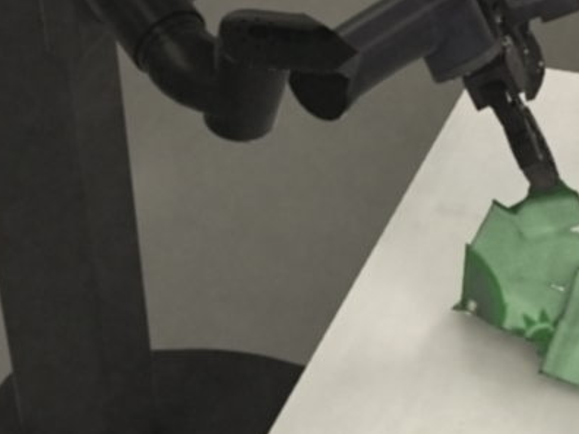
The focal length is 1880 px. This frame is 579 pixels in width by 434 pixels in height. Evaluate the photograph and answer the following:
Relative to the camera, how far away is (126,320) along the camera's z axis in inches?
106.61

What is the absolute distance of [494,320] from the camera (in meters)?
2.287

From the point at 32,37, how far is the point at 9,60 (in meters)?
0.059

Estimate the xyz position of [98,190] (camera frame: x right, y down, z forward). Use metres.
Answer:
(-0.257, -0.035, 2.531)

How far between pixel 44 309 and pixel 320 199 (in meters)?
1.294

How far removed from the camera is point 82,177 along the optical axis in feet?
8.133

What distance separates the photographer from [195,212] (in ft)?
12.647

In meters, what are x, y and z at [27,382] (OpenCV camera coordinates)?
(-0.386, 0.243, 2.756)

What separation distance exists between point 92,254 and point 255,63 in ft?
2.673

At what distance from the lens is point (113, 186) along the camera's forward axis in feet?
8.433

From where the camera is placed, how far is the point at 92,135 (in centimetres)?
247.9

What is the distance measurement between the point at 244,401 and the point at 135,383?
23.5 cm

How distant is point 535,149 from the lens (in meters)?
2.098

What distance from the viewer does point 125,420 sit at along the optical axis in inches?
109.48

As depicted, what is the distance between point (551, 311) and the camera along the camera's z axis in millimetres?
2249

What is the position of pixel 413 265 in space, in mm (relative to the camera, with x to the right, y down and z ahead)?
(164, 64, 2480)
